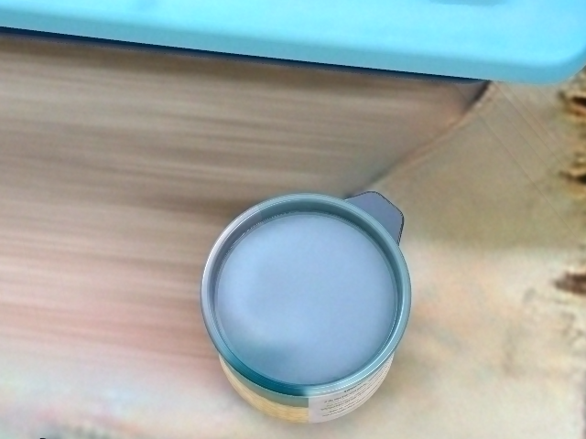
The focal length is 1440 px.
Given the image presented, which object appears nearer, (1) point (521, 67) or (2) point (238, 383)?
(1) point (521, 67)

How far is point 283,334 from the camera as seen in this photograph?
0.441 m

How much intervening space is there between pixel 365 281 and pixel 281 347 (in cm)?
3.3

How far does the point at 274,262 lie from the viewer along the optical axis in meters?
0.448

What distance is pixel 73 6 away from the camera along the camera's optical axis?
1.438 ft

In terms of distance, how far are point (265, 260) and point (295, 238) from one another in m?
0.012

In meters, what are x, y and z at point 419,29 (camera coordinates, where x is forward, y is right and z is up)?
(0.434, 0.038, 0.057)

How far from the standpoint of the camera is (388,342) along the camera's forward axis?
17.03 inches

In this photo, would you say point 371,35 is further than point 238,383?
No

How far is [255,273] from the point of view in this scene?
0.448 metres

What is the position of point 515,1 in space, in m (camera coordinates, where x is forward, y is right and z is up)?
(0.437, 0.067, 0.066)

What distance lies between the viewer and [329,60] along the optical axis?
17.37 inches

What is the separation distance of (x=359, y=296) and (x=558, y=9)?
0.106 m

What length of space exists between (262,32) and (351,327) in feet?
0.309

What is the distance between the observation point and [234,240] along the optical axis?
1.477 feet

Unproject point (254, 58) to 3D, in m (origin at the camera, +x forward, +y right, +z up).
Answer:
(0.503, -0.014, 0.056)

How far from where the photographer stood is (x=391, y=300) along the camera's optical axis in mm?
444

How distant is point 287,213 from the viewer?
1.489 ft
